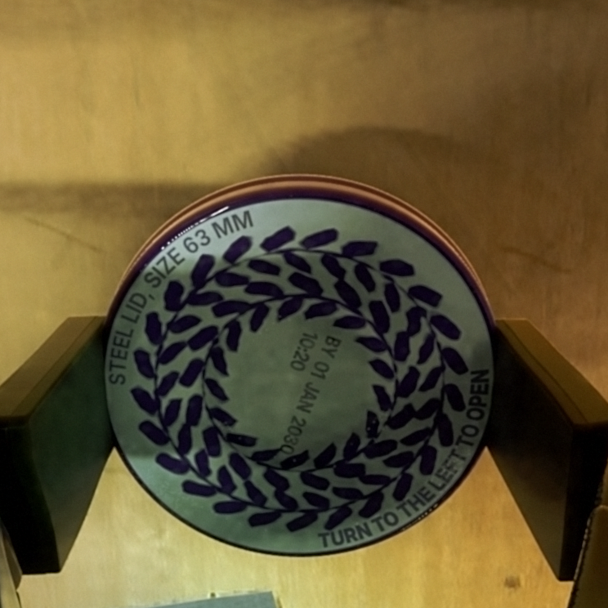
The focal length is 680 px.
<question>What's the distance from my viewpoint to the point at (409,14)? A rough figure will do.</question>
<answer>6 in.</answer>
<question>does the point at (556,460) sit closer to the lens than the point at (430,1) does</question>
<answer>Yes.</answer>
<question>Can you estimate how far the point at (409,14) is from the point at (556,460)? A rough figure will do.</question>
<answer>4 in.</answer>
<question>camera to the point at (287,6) distance pls
A rough figure will do.</question>
<answer>6 in.</answer>
